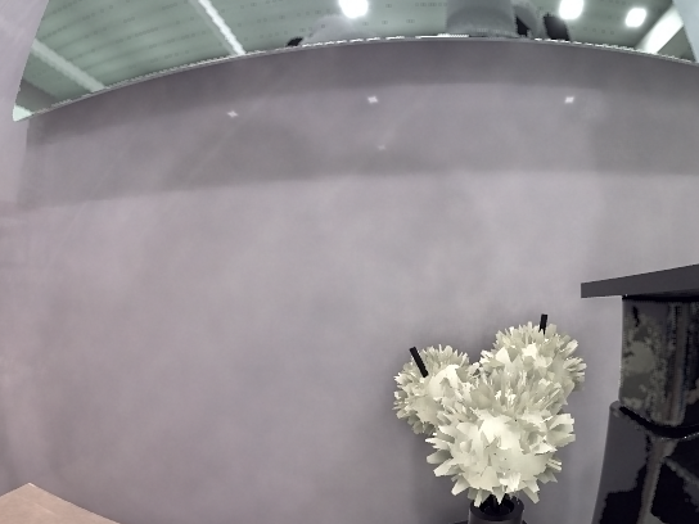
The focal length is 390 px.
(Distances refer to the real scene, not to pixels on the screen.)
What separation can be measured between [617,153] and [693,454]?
0.151 metres

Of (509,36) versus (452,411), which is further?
(509,36)

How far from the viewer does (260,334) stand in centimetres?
18.8

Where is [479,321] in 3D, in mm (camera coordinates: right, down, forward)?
(60, 28, 173)

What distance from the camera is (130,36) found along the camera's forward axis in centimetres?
19.0

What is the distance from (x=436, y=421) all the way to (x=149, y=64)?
0.766 feet

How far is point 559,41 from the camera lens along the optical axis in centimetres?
15.4

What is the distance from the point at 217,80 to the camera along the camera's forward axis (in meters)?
0.199

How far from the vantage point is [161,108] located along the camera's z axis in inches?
8.03

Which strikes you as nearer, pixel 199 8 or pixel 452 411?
pixel 452 411

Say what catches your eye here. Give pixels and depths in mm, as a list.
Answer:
- white flowers (506, 416): 101 mm

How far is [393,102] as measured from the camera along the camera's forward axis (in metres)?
0.184

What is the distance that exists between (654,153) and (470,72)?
0.112 meters

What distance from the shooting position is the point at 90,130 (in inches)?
8.37

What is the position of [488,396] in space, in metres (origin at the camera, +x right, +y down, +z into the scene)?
(0.042, 0.041, 0.109)

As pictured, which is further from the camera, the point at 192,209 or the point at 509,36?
the point at 192,209

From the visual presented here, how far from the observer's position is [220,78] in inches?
7.83

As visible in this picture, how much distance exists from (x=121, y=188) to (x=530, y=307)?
233mm
